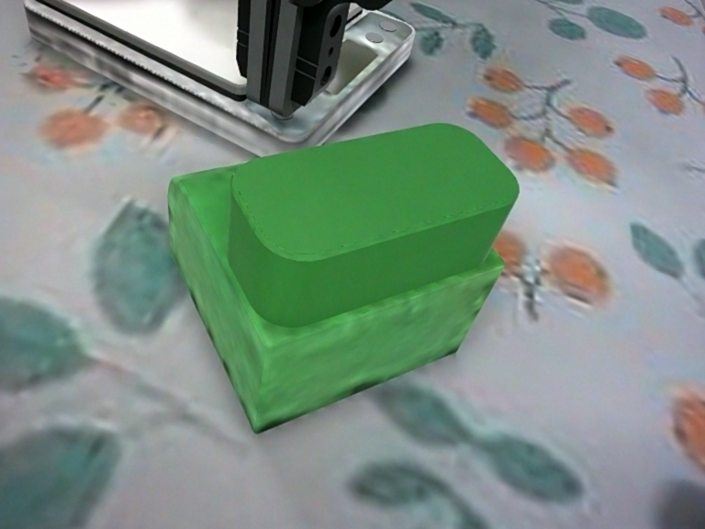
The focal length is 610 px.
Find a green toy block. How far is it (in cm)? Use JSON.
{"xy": [365, 225], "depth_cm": 11.3}
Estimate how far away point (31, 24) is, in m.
0.225
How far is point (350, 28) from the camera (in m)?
0.254
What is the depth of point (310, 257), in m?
0.105
